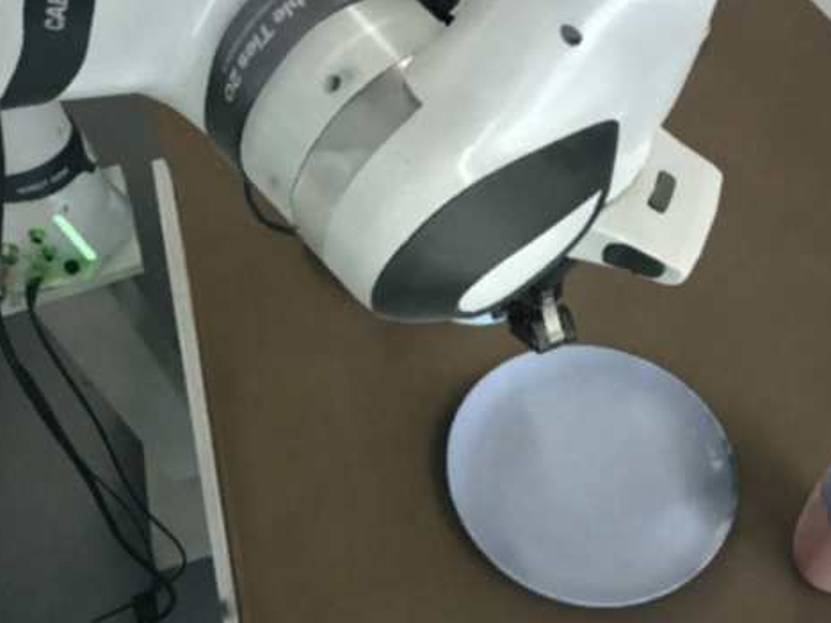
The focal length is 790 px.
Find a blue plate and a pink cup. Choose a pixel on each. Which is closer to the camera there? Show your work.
Blue plate: at (618, 470), depth ~ 63.8 cm
Pink cup: at (826, 556), depth ~ 53.3 cm
Depths: 53.3 < 63.8
Answer: pink cup
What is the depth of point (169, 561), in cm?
138.1
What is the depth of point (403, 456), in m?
0.67
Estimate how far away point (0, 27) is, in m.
0.21
